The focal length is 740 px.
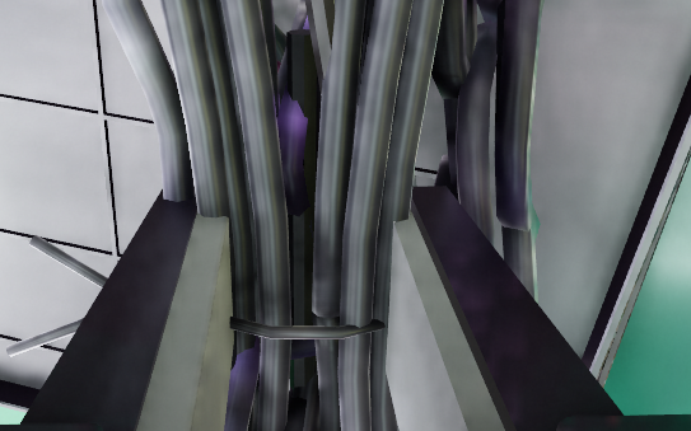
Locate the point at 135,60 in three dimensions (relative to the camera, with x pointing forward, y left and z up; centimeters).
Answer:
(6.4, 1.8, 1.4)

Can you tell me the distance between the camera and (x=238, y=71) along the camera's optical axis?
0.206ft

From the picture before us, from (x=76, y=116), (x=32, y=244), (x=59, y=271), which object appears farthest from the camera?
(x=59, y=271)

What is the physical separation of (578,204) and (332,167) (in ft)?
0.268

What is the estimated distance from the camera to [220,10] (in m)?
0.063

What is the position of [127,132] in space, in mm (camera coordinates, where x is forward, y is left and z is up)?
(146, 44, 17)

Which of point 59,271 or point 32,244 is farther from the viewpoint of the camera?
point 59,271

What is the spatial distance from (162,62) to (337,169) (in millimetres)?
18

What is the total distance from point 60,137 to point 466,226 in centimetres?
11.0

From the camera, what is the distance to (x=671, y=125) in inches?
4.89

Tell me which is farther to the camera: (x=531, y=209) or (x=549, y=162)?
(x=549, y=162)

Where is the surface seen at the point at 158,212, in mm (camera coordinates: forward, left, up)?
(68, 17, 0)

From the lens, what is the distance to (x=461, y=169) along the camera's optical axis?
0.072 metres

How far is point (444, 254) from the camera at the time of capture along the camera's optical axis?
0.061 metres

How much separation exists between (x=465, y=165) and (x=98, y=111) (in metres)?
0.095

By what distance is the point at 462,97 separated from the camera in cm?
7.2

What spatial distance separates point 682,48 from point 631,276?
4.0 centimetres

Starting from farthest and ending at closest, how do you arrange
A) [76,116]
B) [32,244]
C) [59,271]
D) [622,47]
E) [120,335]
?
[59,271] > [76,116] > [622,47] > [32,244] > [120,335]

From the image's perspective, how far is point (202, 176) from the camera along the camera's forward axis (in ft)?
0.220

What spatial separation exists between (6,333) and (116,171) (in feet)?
0.217

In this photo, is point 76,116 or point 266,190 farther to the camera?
point 76,116

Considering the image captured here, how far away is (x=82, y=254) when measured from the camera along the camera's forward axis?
0.166 m

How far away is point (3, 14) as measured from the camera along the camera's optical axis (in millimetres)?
137
